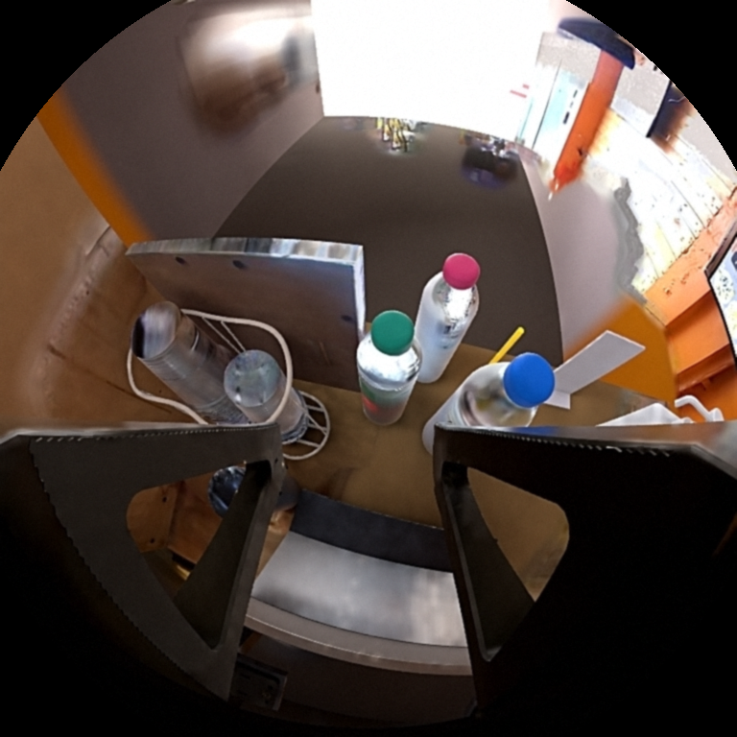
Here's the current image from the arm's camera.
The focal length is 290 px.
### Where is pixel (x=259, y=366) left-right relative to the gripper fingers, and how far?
7.9 centimetres to the left

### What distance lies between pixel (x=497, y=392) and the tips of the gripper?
~10.4 centimetres

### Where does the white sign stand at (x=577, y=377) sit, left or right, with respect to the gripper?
Right

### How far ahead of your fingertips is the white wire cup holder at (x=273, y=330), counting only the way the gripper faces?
~12.8 centimetres

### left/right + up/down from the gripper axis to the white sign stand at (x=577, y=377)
26.7 centimetres to the right and 3.3 centimetres down

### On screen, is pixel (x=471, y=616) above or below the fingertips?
Below

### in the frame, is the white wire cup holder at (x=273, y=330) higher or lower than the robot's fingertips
Higher

